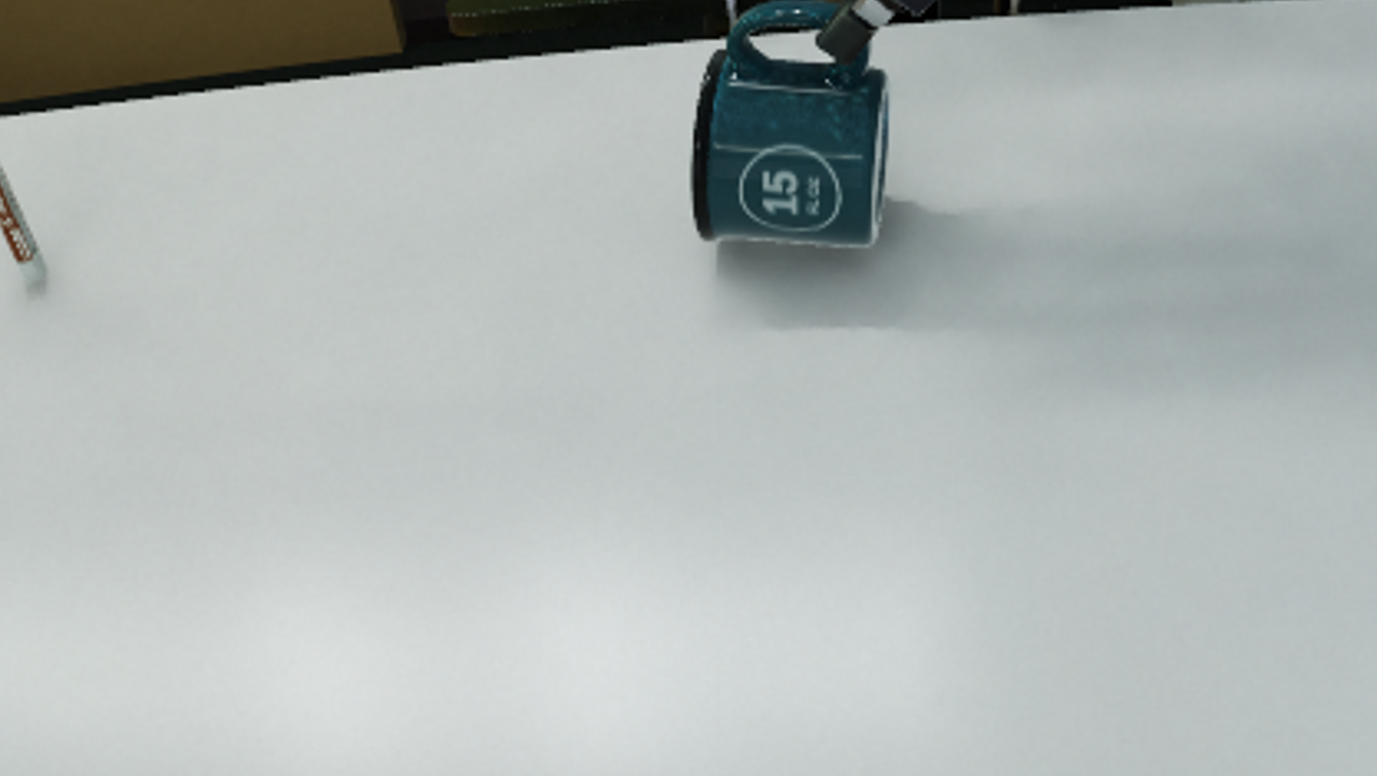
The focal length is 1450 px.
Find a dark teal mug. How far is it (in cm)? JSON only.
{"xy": [764, 143], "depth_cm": 72.6}
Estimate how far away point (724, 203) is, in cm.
73.9
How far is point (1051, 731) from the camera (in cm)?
54.2
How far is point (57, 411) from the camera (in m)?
0.72
